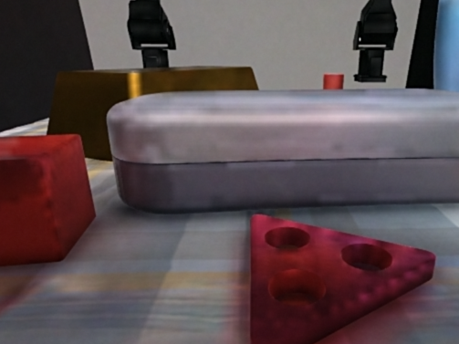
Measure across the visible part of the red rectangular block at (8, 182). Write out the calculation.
Actual size ≈ 3.8 cm
Opposite edges: (7, 136), (11, 265)
Size in the image = √((11 - 7)² + (265 - 136)²) = 129 px
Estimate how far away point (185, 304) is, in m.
0.080
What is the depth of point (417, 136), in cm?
12.2
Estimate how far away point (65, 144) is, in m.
0.102
